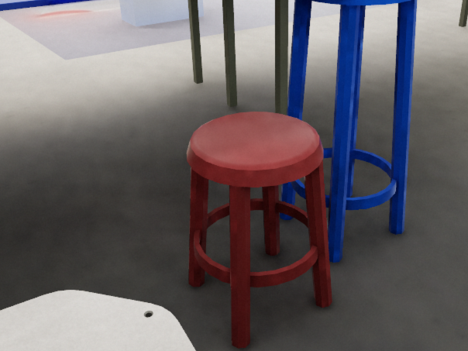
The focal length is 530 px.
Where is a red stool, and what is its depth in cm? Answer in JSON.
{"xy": [297, 153], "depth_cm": 105.5}
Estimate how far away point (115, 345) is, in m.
0.678
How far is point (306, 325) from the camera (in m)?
1.229
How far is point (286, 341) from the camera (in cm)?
118.9
